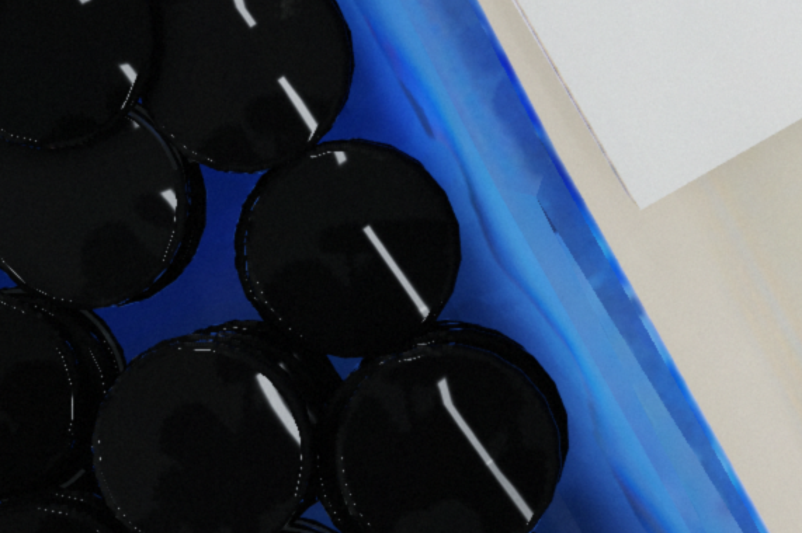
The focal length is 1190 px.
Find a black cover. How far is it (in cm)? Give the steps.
Position in the image: (381, 236)
Edge pixels: (283, 166), (422, 332)
Size in the image = √((422 - 283)² + (332 - 166)²) = 217 px
Real size ≈ 3.6 cm
Distance from the camera = focal length · real size / size in the image = 1190 · 3.6 / 217 = 19.7 cm
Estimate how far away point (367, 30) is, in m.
0.197
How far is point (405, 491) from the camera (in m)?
0.192
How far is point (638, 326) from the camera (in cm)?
18.1
